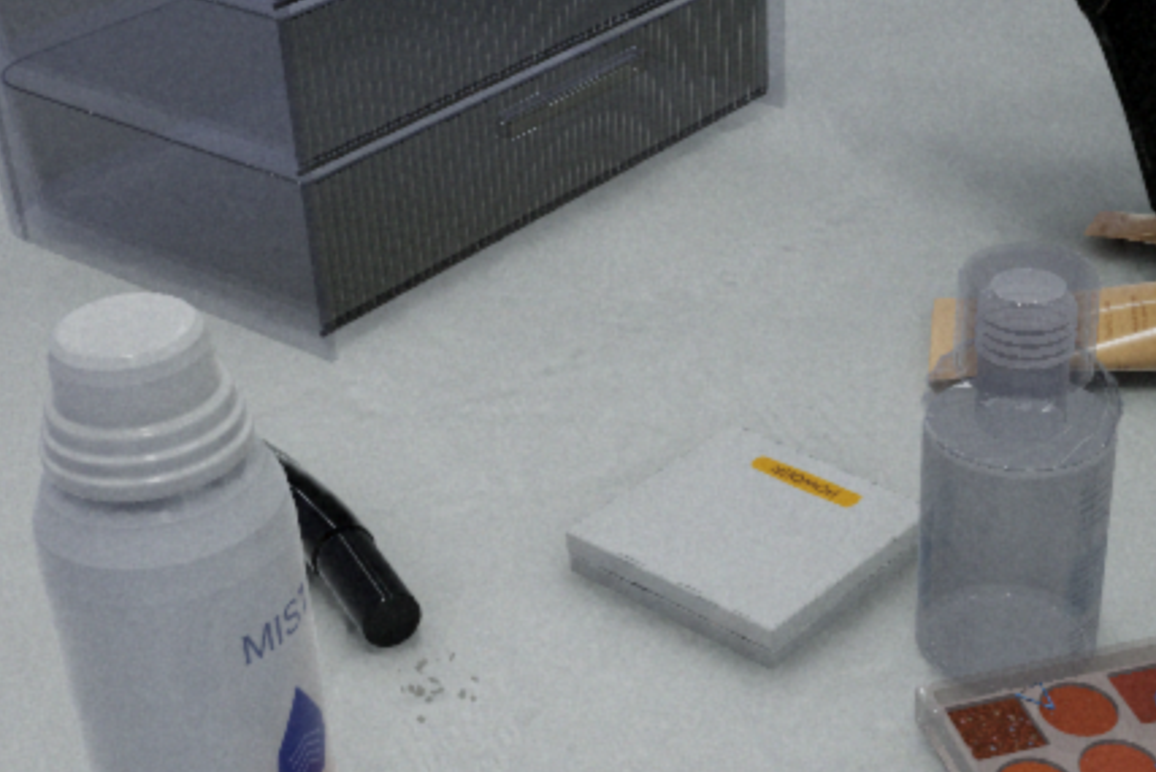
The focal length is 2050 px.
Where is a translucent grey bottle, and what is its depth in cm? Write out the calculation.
Pixel: (992, 494)
Endpoints: (917, 513), (1109, 519)
Size in the image = √((1109 - 917)² + (519 - 513)²) = 192 px
Real size ≈ 4.4 cm
Depth = focal length · real size / size in the image = 2050 · 4.4 / 192 = 47.0 cm
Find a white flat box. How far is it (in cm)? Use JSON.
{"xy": [794, 545], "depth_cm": 52.5}
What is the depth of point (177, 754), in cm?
36.0
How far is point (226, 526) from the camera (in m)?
0.344
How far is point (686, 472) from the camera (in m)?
0.556
